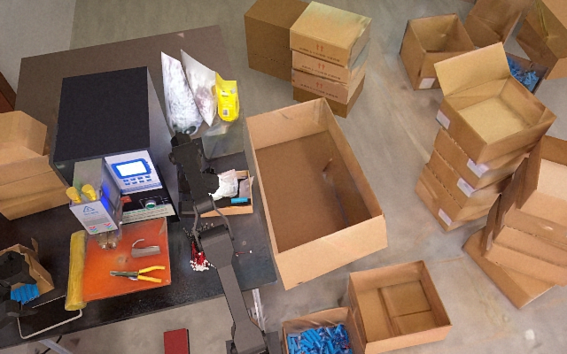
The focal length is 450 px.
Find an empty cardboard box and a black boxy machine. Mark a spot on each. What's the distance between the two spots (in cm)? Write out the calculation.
Empty cardboard box: pixel (415, 308), depth: about 190.0 cm
Black boxy machine: pixel (104, 156), depth: about 106.5 cm
Gap across the image: about 116.0 cm
Depth gap = 190.0 - 106.5 = 83.5 cm
Distance = sqrt(gap across the image^2 + depth gap^2) = sqrt(116.0^2 + 83.5^2) = 142.9 cm
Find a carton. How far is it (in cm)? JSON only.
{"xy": [530, 287], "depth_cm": 184.3}
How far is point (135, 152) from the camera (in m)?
1.07
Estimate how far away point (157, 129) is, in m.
1.22
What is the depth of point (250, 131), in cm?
207.3
